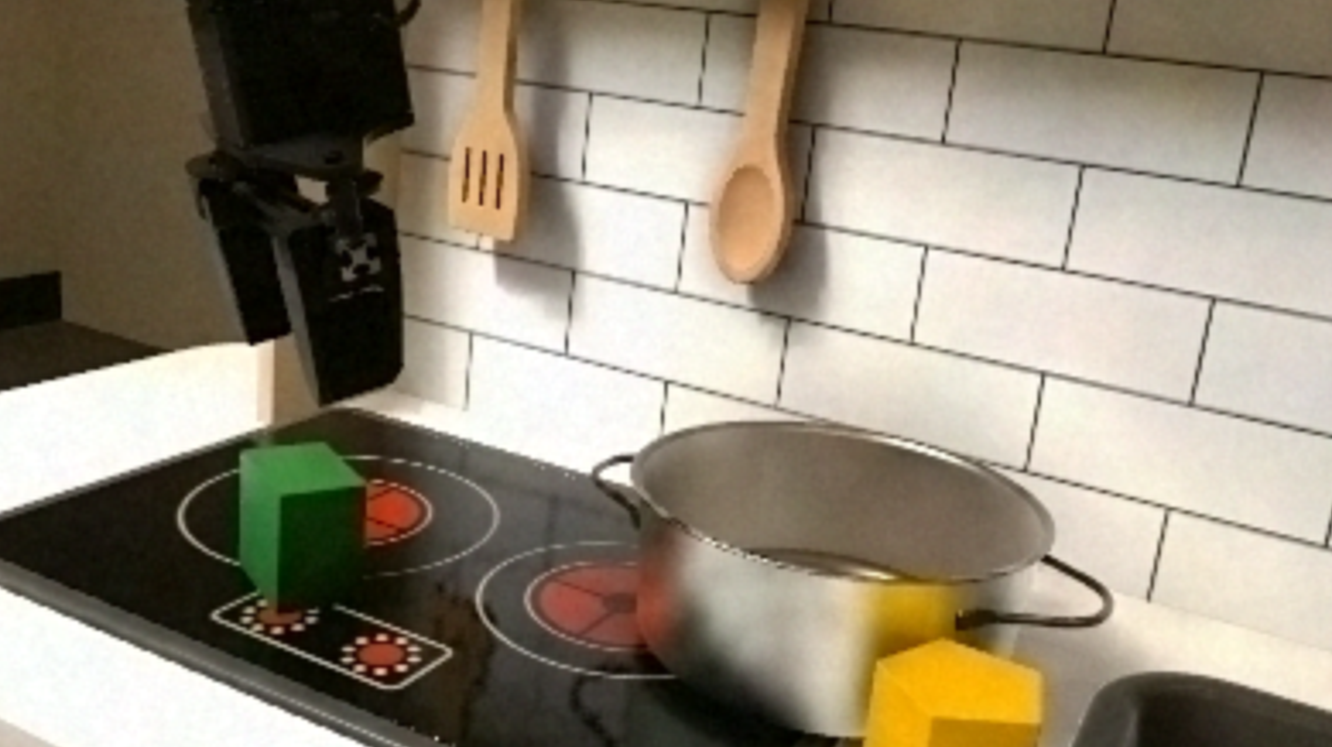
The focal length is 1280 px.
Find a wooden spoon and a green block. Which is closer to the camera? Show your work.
Wooden spoon: at (765, 179), depth ≈ 46.8 cm
Green block: at (327, 543), depth ≈ 36.8 cm
Depths: 36.8 < 46.8
Closer to the camera: green block
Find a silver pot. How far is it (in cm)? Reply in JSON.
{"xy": [898, 549], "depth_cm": 41.9}
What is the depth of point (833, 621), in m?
0.315
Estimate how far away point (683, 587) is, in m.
0.335
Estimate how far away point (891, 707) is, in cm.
29.6
